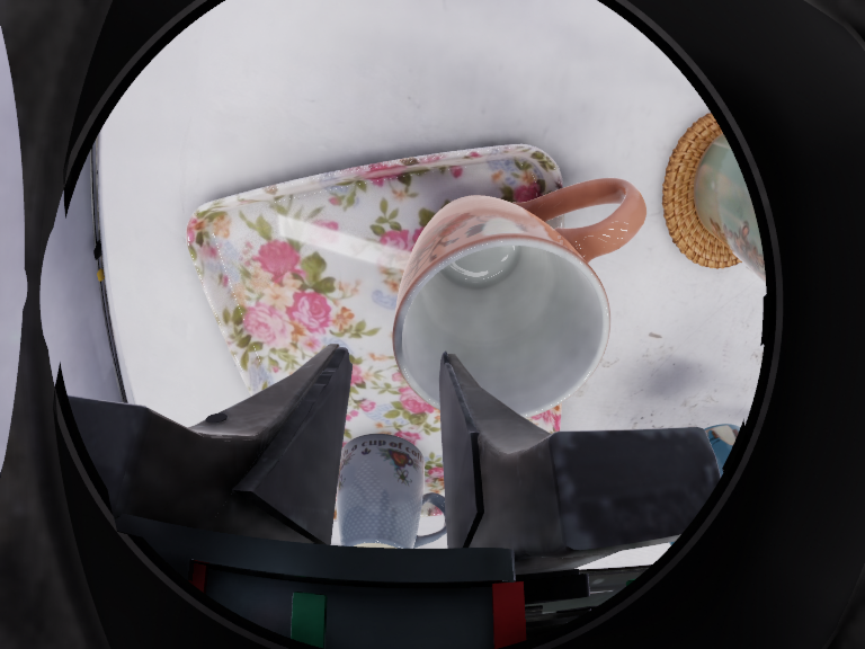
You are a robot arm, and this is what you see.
Is the pointing axis of your fingers within 4.9 centimeters of the orange cup @ 540,322?
No
How much farther forward along the gripper's pointing direction is the orange cup @ 540,322 than the fingertips? I need it in cm.
4.1
Which way, and how far, should the hand shift sideways to be centered on the point at 359,159? I need it in cm.
left: 2.5
Side offset from my fingertips to the woven coaster @ 680,227? I need it in cm.
right: 16.8
